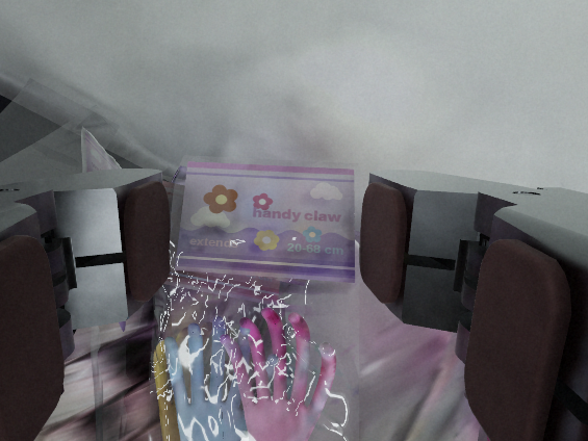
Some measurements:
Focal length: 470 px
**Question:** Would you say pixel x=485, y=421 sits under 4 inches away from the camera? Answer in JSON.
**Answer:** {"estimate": true}

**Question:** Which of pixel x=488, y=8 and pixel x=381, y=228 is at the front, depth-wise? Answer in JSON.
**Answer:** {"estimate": "pixel x=381, y=228"}

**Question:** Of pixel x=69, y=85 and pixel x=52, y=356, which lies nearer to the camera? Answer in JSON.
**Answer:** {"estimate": "pixel x=52, y=356"}

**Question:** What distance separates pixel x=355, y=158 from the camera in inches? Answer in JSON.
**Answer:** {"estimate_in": 10}

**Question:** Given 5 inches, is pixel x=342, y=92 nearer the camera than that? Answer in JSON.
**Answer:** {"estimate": false}

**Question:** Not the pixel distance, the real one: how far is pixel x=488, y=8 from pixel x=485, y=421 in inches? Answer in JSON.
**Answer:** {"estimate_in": 7}

